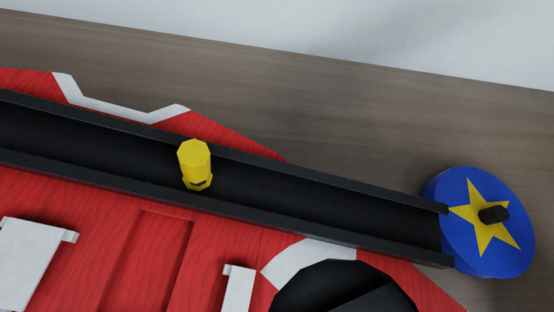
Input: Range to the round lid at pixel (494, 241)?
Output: 30.9 cm
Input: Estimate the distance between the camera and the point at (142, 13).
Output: 35.2 cm
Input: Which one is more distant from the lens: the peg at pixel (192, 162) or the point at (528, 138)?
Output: The point at (528, 138)
